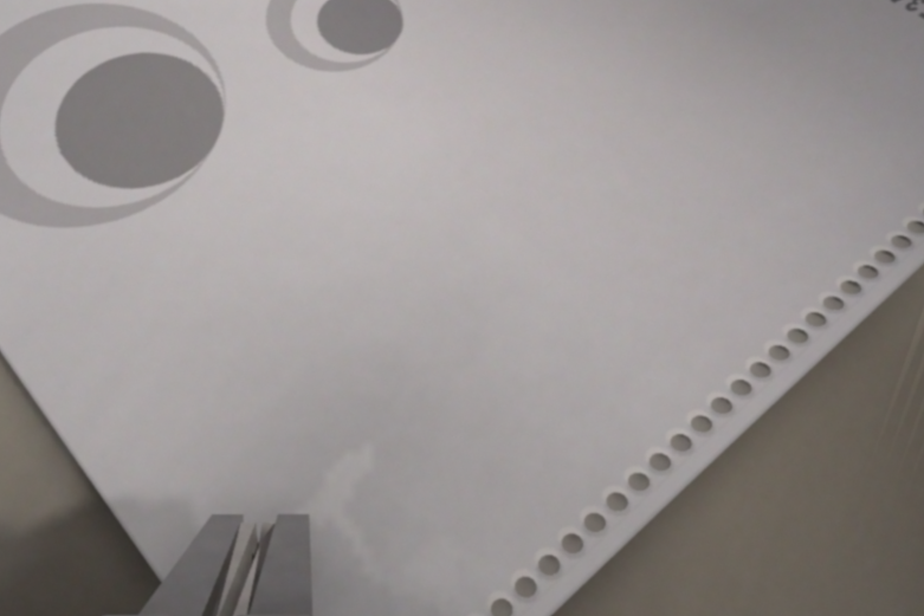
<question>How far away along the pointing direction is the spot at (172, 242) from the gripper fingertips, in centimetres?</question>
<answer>8.1</answer>
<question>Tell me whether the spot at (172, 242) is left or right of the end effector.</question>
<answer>left</answer>
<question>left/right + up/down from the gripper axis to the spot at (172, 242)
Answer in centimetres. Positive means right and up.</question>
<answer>[-3.0, 4.5]</answer>
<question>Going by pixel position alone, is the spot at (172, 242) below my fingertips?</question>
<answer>no</answer>
